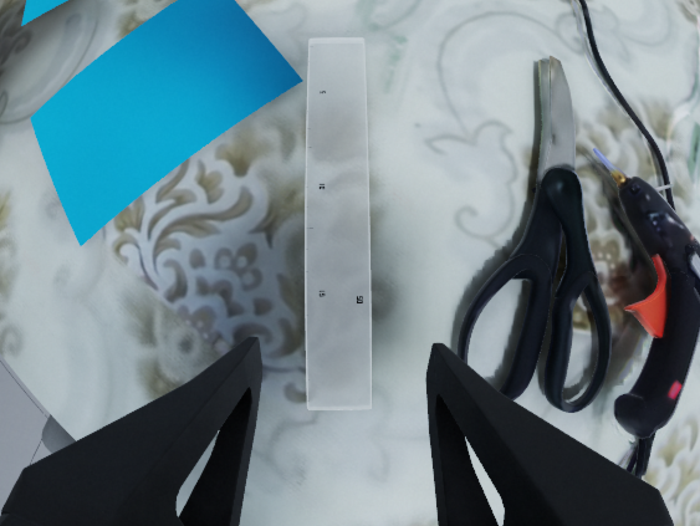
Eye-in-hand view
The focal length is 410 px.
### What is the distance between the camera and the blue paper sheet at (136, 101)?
Somewhere near 0.195 m.

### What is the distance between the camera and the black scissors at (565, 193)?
Somewhere near 0.182 m.

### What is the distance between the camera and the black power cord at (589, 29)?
Somewhere near 0.198 m.

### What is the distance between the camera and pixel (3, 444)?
Somewhere near 0.868 m.

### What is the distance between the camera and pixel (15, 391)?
Somewhere near 0.888 m.

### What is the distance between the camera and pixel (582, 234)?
Somewhere near 0.181 m.

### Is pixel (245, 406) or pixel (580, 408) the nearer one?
I'd say pixel (245, 406).

